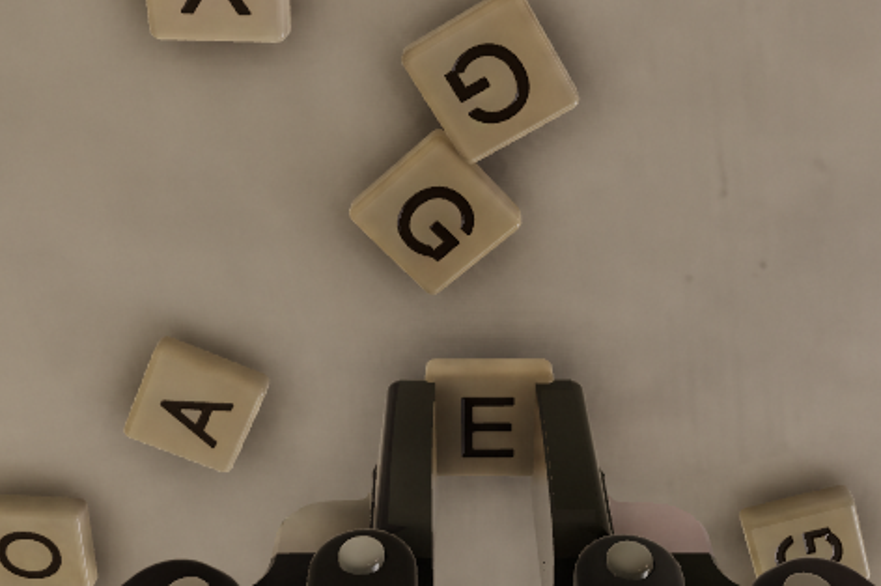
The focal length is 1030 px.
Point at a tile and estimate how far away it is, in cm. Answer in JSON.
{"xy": [211, 402], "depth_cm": 16.8}
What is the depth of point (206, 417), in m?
0.169
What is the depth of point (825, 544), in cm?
17.8
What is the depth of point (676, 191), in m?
0.156
